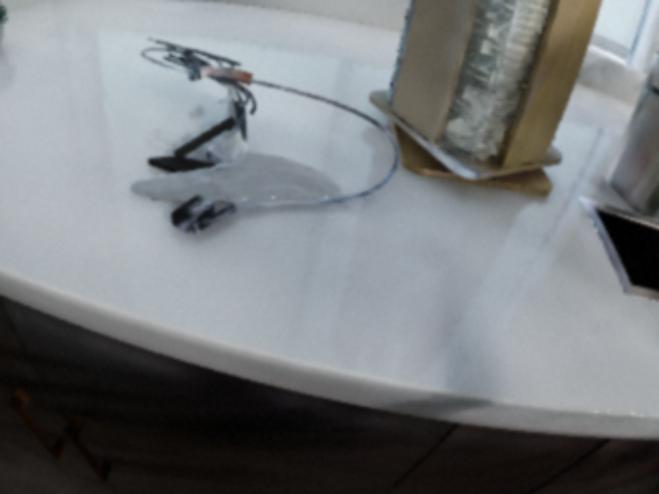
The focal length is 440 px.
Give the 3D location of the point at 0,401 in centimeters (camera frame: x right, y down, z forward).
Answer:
(-56.2, 28.8, 59.5)

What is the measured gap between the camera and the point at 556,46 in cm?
40.5

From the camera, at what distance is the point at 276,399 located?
0.36m

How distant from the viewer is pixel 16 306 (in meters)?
0.36

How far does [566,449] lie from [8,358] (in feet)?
2.12

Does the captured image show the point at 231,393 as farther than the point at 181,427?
No

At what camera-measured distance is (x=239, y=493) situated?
58.2 cm

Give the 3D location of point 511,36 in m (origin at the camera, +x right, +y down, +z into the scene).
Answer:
(0.193, -0.208, 0.395)

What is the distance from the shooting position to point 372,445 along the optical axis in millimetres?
399

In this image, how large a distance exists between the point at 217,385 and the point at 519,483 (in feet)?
1.18

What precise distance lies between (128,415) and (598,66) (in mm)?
1354

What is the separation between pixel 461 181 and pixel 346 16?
770 millimetres

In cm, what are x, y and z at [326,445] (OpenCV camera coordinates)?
(0.2, 19.7, 41.3)

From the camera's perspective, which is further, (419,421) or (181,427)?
(181,427)

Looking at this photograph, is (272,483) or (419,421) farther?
(272,483)

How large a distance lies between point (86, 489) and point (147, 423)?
0.69 metres

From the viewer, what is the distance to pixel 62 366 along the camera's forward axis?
0.42 meters

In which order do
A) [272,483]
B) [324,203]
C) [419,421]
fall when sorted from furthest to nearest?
[272,483] → [324,203] → [419,421]

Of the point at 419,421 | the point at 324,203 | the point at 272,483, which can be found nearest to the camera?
the point at 419,421

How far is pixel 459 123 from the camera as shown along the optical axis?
0.48 metres

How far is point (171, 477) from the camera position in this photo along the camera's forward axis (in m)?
0.60

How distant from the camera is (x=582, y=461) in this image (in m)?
0.39

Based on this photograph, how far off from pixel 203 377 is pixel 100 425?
28.4 cm
